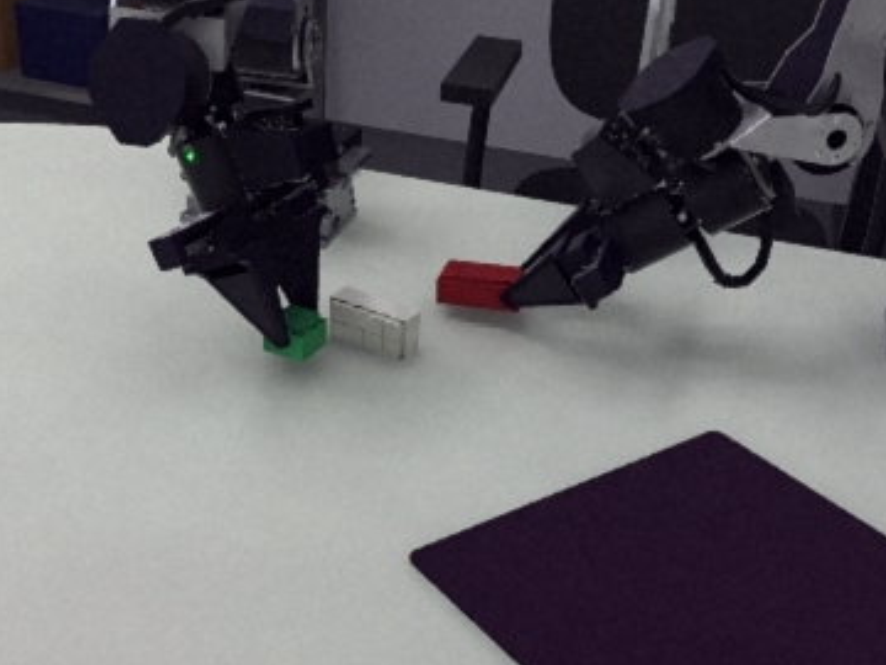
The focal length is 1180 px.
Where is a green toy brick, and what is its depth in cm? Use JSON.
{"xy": [303, 326], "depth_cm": 78.7}
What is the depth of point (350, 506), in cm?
68.7
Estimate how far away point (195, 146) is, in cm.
74.2
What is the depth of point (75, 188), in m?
1.054
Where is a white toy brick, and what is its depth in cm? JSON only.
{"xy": [367, 321], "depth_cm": 83.0}
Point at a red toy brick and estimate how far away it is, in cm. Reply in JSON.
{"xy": [461, 289], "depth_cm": 88.1}
